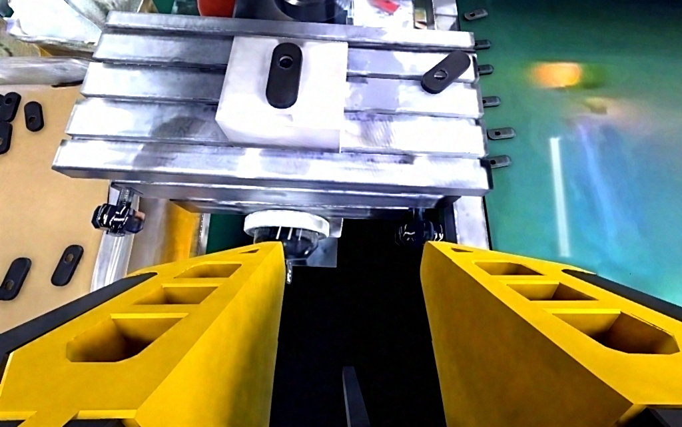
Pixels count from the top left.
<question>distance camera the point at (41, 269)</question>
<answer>0.318 metres</answer>
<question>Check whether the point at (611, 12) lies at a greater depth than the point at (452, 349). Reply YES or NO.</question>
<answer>YES</answer>
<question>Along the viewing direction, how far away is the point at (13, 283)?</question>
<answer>0.308 metres</answer>
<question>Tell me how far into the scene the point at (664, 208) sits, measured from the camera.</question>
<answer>0.424 metres</answer>
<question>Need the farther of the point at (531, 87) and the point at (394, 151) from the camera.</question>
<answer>the point at (531, 87)</answer>
